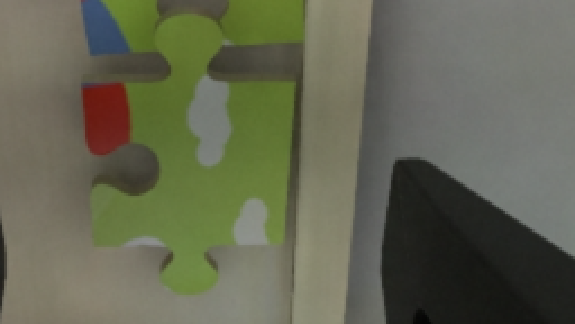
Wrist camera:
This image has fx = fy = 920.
Would you say pixel (81, 239) lies more than 7.9cm from where the camera is? Reply YES or NO.
YES
From the camera, how far is pixel (299, 253)?
14.3cm
Out of pixel (326, 21) and pixel (28, 246), which one is the farther away?
pixel (28, 246)
Tell me the distance between the camera and pixel (165, 41).
12.0cm
How far away does pixel (281, 131) sit from the point where this was shot?
13.0cm
Estimate the camera's range to pixel (106, 106).
12.4cm
Measure the straight-line distance from pixel (326, 21) to pixel (106, 106).
3.2cm
